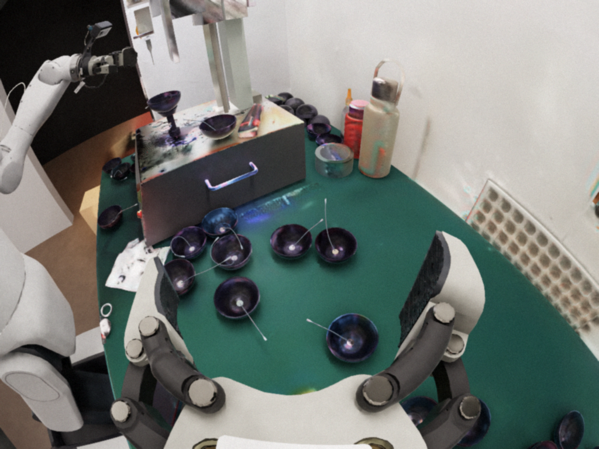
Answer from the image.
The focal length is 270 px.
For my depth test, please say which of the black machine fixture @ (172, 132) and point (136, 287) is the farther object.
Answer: The black machine fixture @ (172, 132).
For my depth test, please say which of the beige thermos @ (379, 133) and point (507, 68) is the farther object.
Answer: The beige thermos @ (379, 133).
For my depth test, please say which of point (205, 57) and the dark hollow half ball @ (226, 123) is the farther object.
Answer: Point (205, 57).
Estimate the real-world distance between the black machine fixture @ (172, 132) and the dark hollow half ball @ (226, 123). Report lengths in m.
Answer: Around 0.131 meters.
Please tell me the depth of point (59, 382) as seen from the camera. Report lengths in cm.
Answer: Around 32.0 centimeters.
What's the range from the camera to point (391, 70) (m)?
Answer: Around 0.579 meters.
